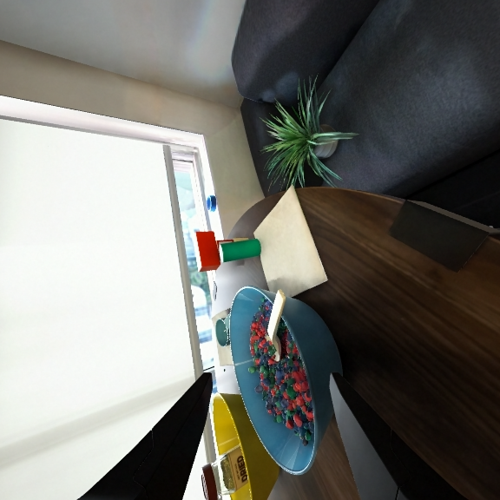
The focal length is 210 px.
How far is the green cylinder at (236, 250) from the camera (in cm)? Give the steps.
True span ≈ 6.2 cm
Opposite edges: (219, 253), (260, 247)
Apparent span = √((260 - 219)² + (253 - 247)²) = 41 px
Distance from the camera = focal length · true span / apparent span = 210 · 6.2 / 41 = 31.8 cm
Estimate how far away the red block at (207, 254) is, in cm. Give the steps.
True span ≈ 6.4 cm
Opposite edges: (203, 231), (210, 270)
Apparent span = √((210 - 203)² + (270 - 231)²) = 40 px
Distance from the camera = focal length · true span / apparent span = 210 · 6.4 / 40 = 33.6 cm
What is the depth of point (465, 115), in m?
0.622
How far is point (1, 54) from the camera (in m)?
0.911
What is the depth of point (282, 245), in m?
0.285
